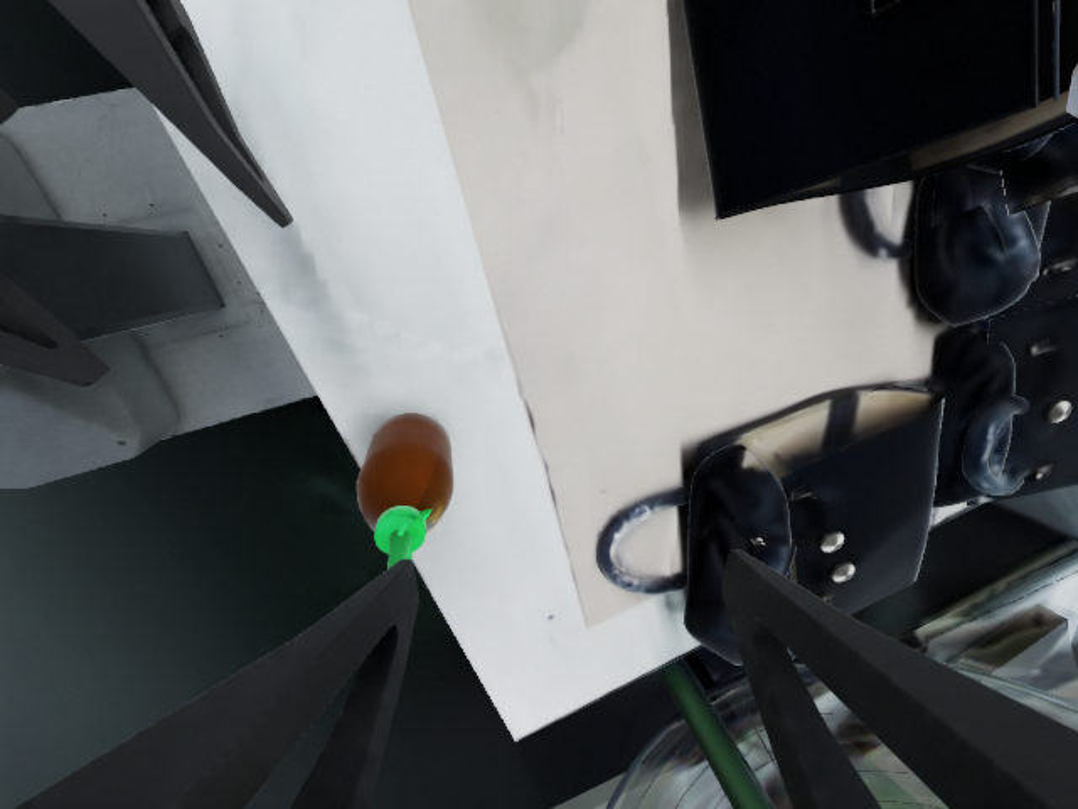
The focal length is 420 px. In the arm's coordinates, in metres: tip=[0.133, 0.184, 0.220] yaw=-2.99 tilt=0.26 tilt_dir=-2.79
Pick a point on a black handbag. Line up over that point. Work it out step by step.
Black handbag: pixel (856, 472)
Where the gripper would land: (478, 361)
Offset right in the picture ≈ 0.335 m
Offset up in the picture ≈ -0.123 m
Picture right, in the arm's axes = (cos(yaw), sin(yaw)) = (cos(-2.99), sin(-2.99)) = (-0.989, -0.151)
Picture up, in the arm's axes = (-sin(yaw), cos(yaw)) = (0.151, -0.989)
Move = offset right · picture right + offset up · picture up = 0.335 · (-0.989, -0.151) + (-0.123) · (0.151, -0.989) = (-0.350, 0.071) m
New position = tip + move = (0.133, 0.184) + (-0.350, 0.071) = (-0.217, 0.255) m
Distance to move = √((-0.350)² + 0.071²) = 0.357 m
Lined up already (within 0.02 m)? 0.357 ≥ 0.02, so no
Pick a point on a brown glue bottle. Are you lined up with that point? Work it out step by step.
Brown glue bottle: pixel (413, 459)
Where the gripper would land: (478, 361)
Offset right in the picture ≈ -0.050 m
Offset up in the picture ≈ -0.038 m
Picture right, in the arm's axes = (cos(yaw), sin(yaw)) = (cos(-2.99), sin(-2.99)) = (-0.989, -0.151)
Picture up, in the arm's axes = (-sin(yaw), cos(yaw)) = (0.151, -0.989)
Move = offset right · picture right + offset up · picture up = -0.050 · (-0.989, -0.151) + (-0.038) · (0.151, -0.989) = (0.044, 0.045) m
New position = tip + move = (0.133, 0.184) + (0.044, 0.045) = (0.177, 0.229) m
Distance to move = √(0.044² + 0.045²) = 0.063 m
Lined up (within 0.02 m)? 0.063 ≥ 0.02, so no
